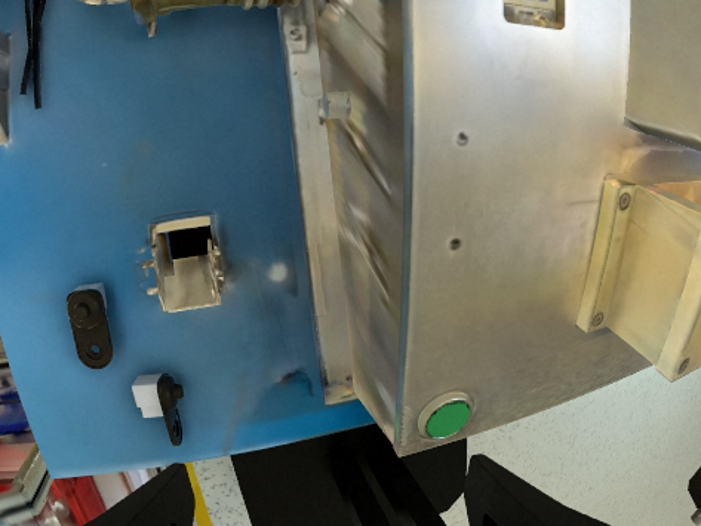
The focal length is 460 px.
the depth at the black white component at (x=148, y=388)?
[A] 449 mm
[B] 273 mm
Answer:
[B] 273 mm
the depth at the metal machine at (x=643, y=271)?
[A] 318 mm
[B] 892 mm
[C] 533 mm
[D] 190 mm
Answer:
[D] 190 mm
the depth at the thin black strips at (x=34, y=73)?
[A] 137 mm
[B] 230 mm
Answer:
[B] 230 mm
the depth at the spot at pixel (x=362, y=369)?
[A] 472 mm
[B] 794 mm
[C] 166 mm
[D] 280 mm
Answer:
[D] 280 mm
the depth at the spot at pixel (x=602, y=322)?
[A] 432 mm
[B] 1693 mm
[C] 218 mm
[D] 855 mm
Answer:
[C] 218 mm
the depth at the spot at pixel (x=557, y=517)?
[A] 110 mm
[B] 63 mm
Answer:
[B] 63 mm
